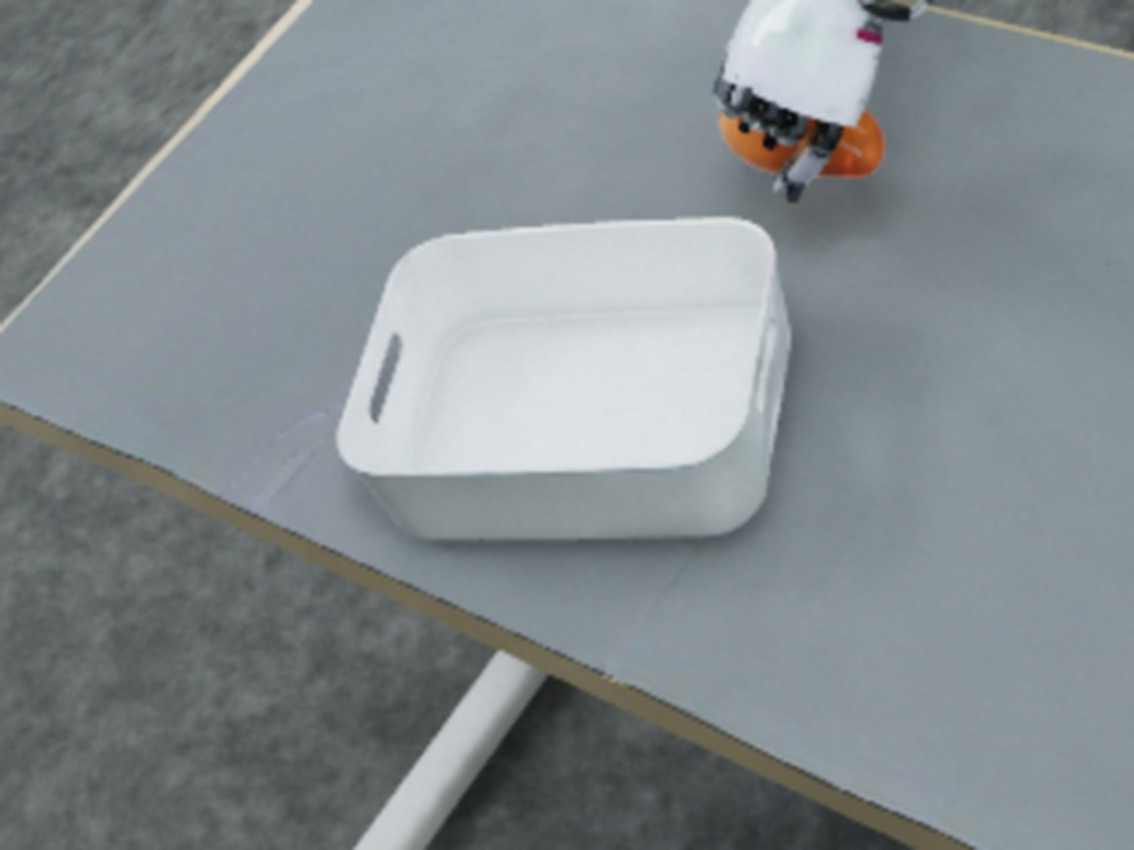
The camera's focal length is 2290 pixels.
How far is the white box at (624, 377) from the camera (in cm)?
153.2
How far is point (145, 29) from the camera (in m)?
3.359
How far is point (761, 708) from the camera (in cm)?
135.9
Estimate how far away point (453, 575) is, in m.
1.496
